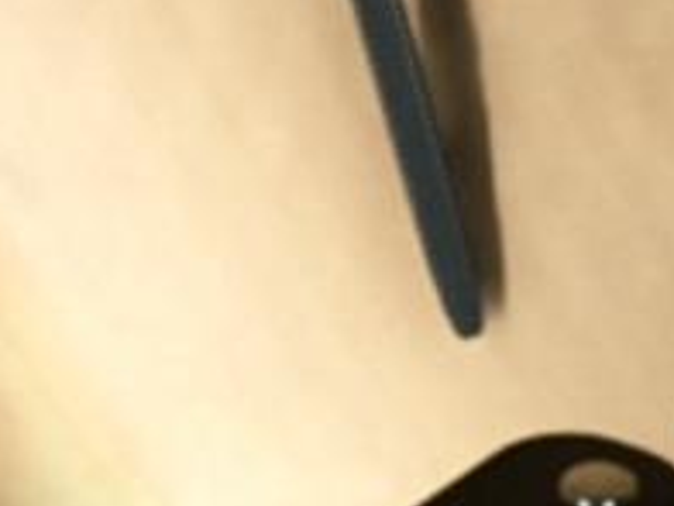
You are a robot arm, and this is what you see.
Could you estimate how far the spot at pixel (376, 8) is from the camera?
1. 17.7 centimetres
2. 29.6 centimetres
1
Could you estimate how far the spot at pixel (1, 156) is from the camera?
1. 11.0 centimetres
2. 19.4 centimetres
2
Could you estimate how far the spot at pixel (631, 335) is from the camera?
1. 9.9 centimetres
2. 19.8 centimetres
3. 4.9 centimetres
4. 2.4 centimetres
2
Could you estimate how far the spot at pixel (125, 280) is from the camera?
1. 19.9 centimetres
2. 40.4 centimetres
1
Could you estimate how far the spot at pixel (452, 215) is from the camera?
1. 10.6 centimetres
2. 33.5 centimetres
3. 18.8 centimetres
3
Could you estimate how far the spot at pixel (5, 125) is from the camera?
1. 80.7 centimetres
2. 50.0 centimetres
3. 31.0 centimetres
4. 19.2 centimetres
4
